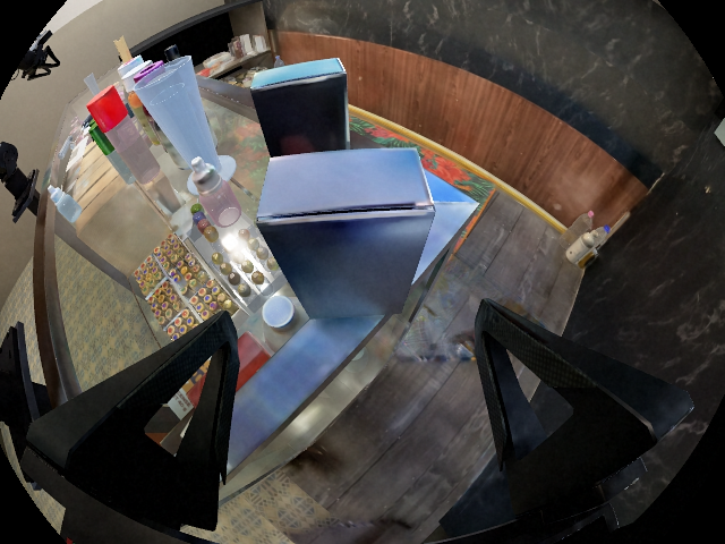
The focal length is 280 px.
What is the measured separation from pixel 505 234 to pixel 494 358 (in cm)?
148.3

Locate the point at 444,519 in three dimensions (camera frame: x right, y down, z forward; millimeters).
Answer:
(318, 959, 734)

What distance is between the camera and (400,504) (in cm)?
79.9

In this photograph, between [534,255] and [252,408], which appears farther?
[534,255]

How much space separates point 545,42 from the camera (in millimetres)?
705

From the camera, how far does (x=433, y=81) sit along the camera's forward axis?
1.274 meters

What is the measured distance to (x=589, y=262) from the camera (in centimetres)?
117.9

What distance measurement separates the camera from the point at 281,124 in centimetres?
15.9

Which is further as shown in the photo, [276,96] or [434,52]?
[434,52]

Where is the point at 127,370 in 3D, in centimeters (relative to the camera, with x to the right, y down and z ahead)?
(-6.0, 2.5, 5.0)

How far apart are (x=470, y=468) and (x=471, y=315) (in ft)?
2.192

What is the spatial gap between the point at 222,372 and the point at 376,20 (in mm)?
1838

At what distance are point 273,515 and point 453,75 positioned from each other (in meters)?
2.232

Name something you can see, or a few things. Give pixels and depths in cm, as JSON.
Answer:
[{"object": "dark blue box", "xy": [334, 249], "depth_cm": 10.2}, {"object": "pink dropper bottle", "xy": [223, 203], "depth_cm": 18.7}, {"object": "translucent measuring cylinder", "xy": [178, 109], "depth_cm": 15.3}, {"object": "red cap bottle", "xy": [138, 153], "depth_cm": 21.1}]

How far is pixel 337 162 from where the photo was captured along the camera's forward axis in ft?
0.313

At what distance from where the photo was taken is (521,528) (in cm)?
4.3

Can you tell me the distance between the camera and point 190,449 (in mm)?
67
